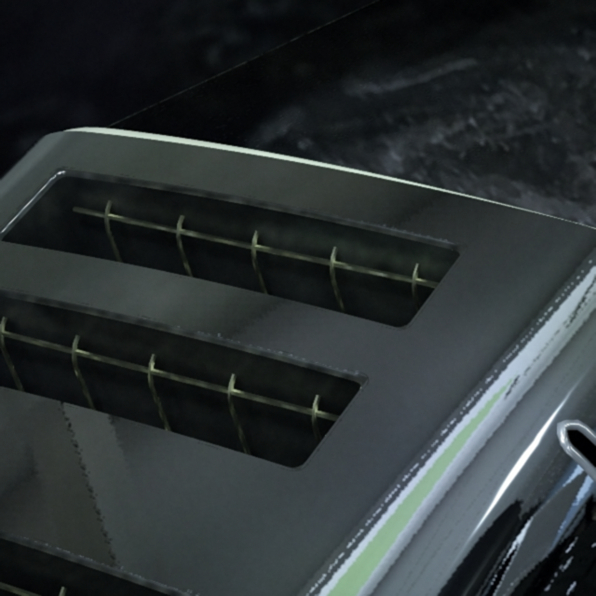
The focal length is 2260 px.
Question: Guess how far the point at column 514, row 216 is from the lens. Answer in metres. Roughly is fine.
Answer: 0.56 metres.

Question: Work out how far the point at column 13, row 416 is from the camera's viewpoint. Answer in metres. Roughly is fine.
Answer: 0.55 metres.

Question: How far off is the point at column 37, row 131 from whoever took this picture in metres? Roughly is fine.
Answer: 0.94 metres.

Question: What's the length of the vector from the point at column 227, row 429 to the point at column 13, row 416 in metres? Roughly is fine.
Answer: 0.06 metres.

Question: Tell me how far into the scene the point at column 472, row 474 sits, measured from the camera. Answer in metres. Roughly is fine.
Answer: 0.50 metres.

